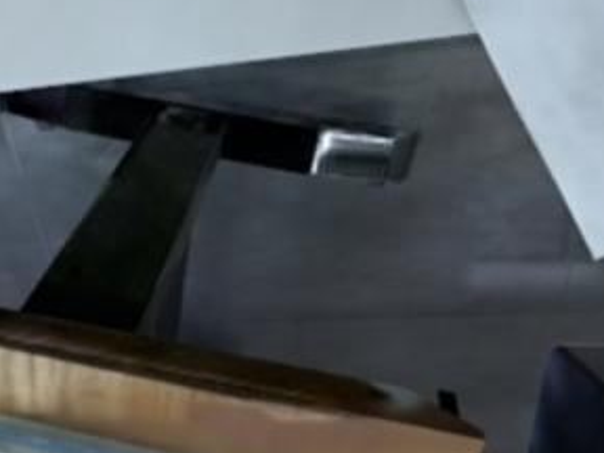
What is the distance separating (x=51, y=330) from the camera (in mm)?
507

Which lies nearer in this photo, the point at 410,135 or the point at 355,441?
the point at 355,441

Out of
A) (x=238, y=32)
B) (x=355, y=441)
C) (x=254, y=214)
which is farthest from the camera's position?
(x=254, y=214)

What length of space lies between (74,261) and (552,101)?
497mm

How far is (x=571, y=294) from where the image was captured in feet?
4.209

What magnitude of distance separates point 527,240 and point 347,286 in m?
0.305

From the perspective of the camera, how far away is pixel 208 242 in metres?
1.268

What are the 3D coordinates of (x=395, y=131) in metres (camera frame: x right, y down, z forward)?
(0.139, -0.144, 1.161)

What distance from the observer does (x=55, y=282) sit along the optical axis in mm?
607

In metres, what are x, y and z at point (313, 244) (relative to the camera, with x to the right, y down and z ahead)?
(0.016, 0.034, 1.260)

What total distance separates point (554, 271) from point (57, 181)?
0.868 metres

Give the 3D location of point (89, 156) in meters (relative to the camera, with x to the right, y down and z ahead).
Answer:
(-0.369, -0.120, 1.200)

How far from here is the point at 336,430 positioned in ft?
1.642

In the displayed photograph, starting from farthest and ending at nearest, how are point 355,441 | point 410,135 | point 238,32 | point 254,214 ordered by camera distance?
point 254,214
point 410,135
point 355,441
point 238,32

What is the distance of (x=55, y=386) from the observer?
0.500 m

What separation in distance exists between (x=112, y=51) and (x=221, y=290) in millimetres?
1089

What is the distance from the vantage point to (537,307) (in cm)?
129.8

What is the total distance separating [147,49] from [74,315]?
0.380 meters

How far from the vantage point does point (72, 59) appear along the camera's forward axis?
0.246m

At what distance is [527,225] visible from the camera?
122.6cm

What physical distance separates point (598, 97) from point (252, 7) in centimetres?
11.3

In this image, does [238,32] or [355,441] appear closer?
[238,32]

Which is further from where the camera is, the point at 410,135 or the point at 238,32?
the point at 410,135
